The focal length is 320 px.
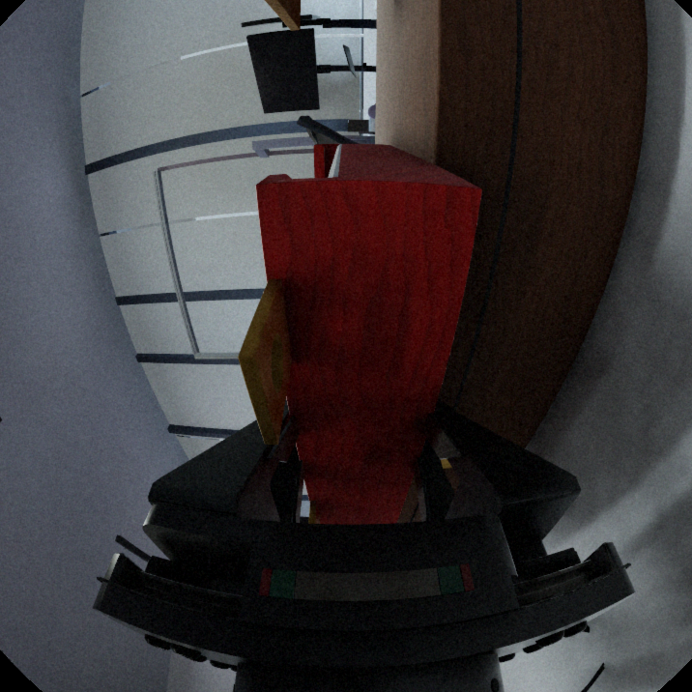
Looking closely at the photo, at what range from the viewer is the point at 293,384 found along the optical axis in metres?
0.09

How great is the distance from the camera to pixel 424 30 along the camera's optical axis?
0.07 m

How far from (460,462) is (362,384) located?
0.03 m

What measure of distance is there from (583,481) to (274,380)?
0.16 m

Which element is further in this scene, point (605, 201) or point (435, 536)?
point (605, 201)

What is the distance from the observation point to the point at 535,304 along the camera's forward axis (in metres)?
0.12

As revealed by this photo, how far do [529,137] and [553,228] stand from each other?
0.04 meters

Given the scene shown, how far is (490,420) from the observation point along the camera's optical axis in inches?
6.34

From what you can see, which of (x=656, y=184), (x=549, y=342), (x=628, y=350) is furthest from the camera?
(x=549, y=342)

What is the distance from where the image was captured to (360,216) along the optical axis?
6.0cm

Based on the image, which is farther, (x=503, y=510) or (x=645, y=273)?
(x=645, y=273)

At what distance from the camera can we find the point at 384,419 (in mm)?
99

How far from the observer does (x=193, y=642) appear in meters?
0.03

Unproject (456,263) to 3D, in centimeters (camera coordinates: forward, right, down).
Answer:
(6.6, 2.4, -1.8)

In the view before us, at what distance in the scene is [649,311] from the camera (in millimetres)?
85

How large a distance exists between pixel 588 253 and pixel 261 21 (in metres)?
1.69

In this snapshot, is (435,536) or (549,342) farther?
(549,342)

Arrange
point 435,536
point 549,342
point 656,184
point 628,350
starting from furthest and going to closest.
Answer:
1. point 549,342
2. point 628,350
3. point 656,184
4. point 435,536

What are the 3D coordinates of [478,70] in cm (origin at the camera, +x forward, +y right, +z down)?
(6.6, 4.0, -8.3)

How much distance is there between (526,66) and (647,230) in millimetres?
77

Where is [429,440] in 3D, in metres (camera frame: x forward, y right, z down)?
(0.095, 0.026, 0.029)

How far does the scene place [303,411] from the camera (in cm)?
9.6
